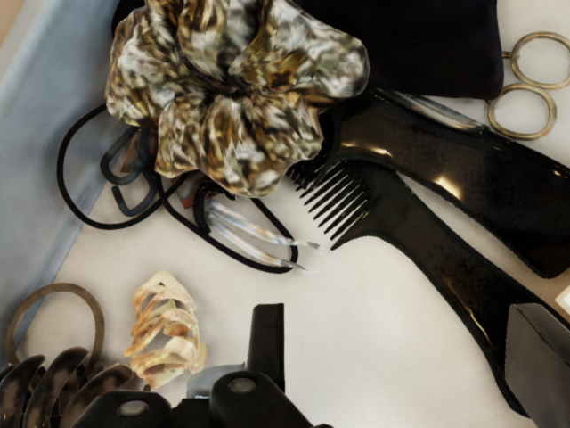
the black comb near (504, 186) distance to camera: 26.9cm.
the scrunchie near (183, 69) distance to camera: 27.4cm.
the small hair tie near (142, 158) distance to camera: 32.9cm.
